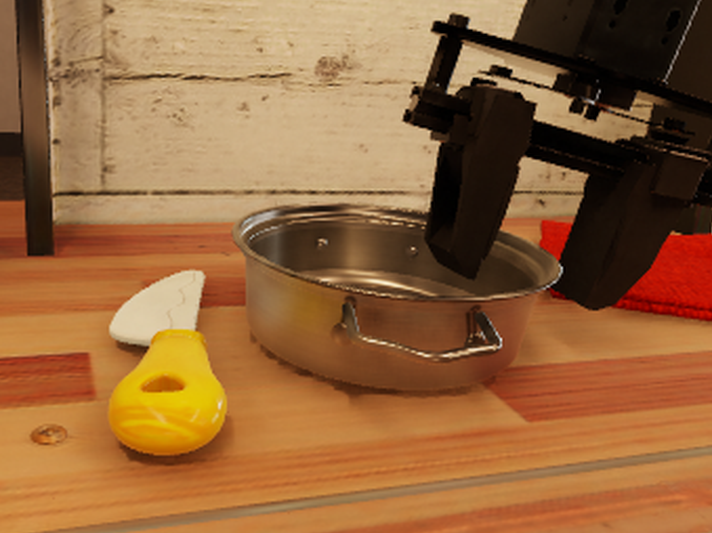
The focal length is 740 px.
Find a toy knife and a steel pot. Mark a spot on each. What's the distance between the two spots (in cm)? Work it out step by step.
Toy knife: pixel (190, 406), depth ≈ 16.0 cm
Steel pot: pixel (339, 324), depth ≈ 19.3 cm
Gap in the image plane ≈ 3.9 cm
Depth gap = 19.3 − 16.0 = 3.3 cm
Distance = √(gap in the image plane² + depth gap²) = √(3.9² + 3.3²) = 5.1 cm
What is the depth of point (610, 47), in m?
0.20
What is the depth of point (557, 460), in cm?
17.4
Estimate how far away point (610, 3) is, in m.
0.19
